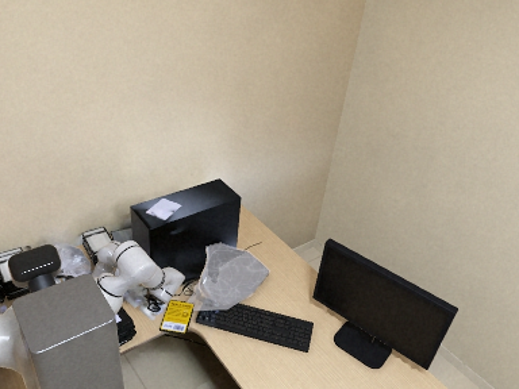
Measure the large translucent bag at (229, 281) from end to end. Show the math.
Real size ≈ 25.9 cm
Edges: (220, 309), (241, 248)
Size in pixels = √((241 - 220)² + (309 - 248)²) = 65 px
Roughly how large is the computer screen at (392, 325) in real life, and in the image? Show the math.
Real size ≈ 47.0 cm
Edges: (314, 283), (437, 350)
Size in pixels = √((437 - 314)² + (350 - 283)²) = 140 px
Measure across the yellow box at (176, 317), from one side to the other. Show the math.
Real size ≈ 10.4 cm
Edges: (165, 313), (190, 322)
Size in pixels = √((190 - 165)² + (322 - 313)²) = 27 px
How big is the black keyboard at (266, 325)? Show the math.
Real size ≈ 40.3 cm
Edges: (207, 310), (310, 337)
Size in pixels = √((310 - 207)² + (337 - 310)²) = 106 px
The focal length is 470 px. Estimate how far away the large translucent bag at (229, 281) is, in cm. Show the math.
Distance from the camera = focal length · real size / size in pixels = 470 · 25.9 / 65 = 187.3 cm
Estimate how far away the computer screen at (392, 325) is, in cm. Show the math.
Distance from the camera = focal length · real size / size in pixels = 470 · 47.0 / 140 = 157.8 cm
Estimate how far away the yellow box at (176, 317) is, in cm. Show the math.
Distance from the camera = focal length · real size / size in pixels = 470 · 10.4 / 27 = 181.0 cm
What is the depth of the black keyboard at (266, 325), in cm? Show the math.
Distance from the camera = focal length · real size / size in pixels = 470 · 40.3 / 106 = 178.7 cm
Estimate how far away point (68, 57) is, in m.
1.65
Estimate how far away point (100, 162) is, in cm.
194.2
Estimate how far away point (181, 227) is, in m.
1.74
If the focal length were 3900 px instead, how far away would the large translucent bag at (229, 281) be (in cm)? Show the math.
Distance from the camera = focal length · real size / size in pixels = 3900 · 25.9 / 65 = 1554.0 cm
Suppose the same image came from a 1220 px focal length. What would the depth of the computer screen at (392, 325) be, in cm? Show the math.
Distance from the camera = focal length · real size / size in pixels = 1220 · 47.0 / 140 = 409.6 cm
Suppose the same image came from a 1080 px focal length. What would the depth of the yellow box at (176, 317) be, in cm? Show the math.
Distance from the camera = focal length · real size / size in pixels = 1080 · 10.4 / 27 = 416.0 cm
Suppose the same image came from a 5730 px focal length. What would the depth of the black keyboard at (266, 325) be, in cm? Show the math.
Distance from the camera = focal length · real size / size in pixels = 5730 · 40.3 / 106 = 2178.5 cm
